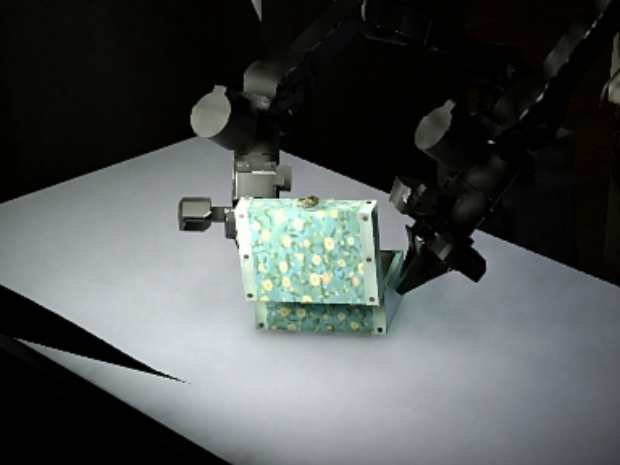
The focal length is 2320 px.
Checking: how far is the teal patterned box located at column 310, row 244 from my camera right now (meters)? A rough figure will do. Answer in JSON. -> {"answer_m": 2.7}
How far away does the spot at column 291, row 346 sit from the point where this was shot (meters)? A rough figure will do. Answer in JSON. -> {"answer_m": 2.7}
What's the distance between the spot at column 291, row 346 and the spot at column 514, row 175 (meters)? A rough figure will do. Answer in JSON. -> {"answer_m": 0.3}
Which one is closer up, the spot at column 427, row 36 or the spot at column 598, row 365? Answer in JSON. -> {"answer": "spot at column 598, row 365"}
